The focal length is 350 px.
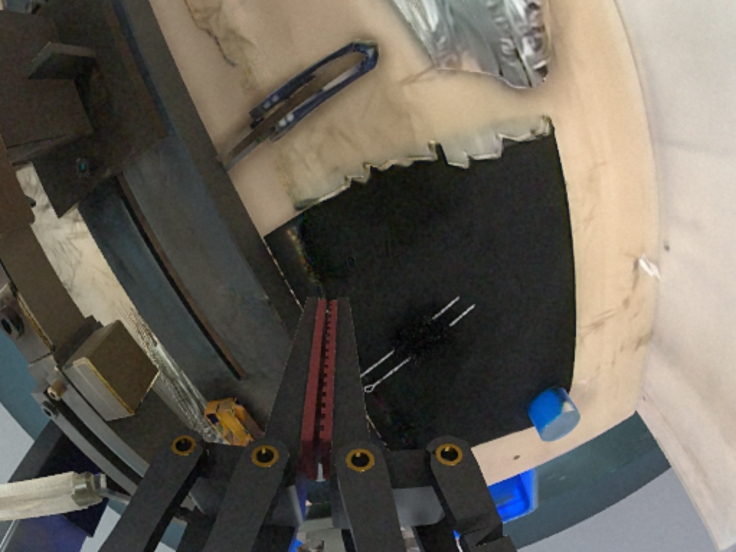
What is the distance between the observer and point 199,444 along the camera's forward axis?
0.218 feet

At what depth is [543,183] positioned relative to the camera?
23.0 cm

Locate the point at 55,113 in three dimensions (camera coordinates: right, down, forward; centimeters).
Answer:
(-16.0, -8.2, 11.1)

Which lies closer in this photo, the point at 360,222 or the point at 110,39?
the point at 110,39

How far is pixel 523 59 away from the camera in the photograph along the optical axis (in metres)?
0.171

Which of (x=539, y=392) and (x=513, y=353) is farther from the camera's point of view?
(x=539, y=392)

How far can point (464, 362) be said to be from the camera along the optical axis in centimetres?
29.8

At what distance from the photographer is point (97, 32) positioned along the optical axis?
115 millimetres

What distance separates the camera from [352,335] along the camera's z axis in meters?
0.117

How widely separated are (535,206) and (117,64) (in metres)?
0.291

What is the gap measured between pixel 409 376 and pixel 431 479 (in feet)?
0.790

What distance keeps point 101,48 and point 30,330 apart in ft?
0.506

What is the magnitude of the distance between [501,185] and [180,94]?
0.227 metres

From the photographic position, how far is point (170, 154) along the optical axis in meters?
0.168

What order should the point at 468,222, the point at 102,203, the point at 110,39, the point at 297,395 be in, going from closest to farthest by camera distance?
the point at 297,395
the point at 110,39
the point at 102,203
the point at 468,222

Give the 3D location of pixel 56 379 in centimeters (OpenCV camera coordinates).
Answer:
(-11.1, 4.0, 8.5)

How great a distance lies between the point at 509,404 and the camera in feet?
1.085
